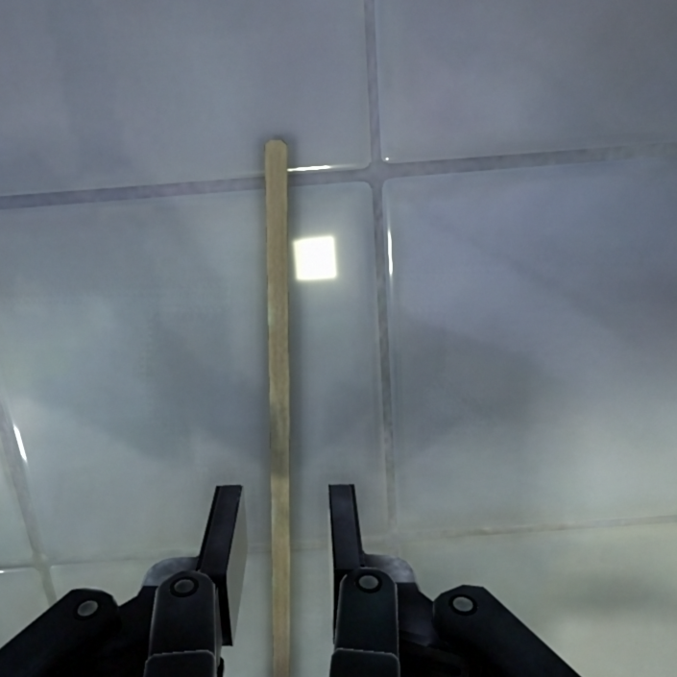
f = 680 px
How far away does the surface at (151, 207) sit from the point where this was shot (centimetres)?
About 17.5 centimetres.
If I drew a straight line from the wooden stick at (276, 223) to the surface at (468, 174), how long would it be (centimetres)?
approx 5.0 centimetres
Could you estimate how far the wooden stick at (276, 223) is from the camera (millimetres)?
I'd say 175 millimetres.
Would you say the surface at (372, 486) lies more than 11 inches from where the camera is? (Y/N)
N
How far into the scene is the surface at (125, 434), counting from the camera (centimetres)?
Roughly 19.7 centimetres from the viewpoint.
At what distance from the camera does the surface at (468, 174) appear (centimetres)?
Approximately 17.5 centimetres.
